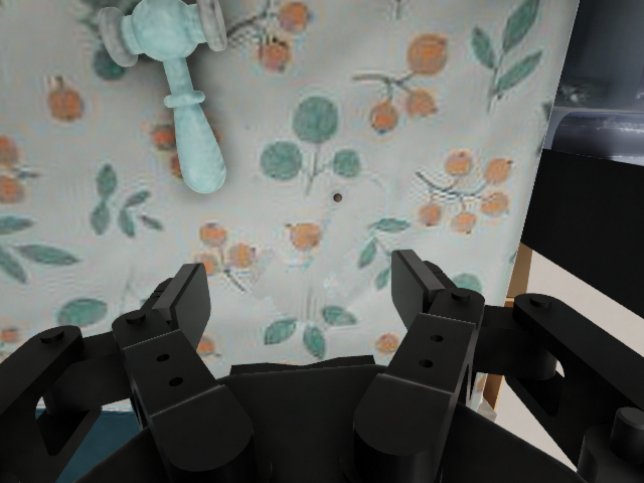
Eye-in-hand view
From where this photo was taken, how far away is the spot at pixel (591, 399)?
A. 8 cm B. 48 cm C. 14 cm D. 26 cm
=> A. 8 cm
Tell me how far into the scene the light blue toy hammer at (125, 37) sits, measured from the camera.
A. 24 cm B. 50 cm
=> A. 24 cm
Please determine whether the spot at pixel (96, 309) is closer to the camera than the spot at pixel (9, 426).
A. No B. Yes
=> A. No
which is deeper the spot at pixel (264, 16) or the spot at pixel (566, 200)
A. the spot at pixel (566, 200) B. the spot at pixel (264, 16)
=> A. the spot at pixel (566, 200)
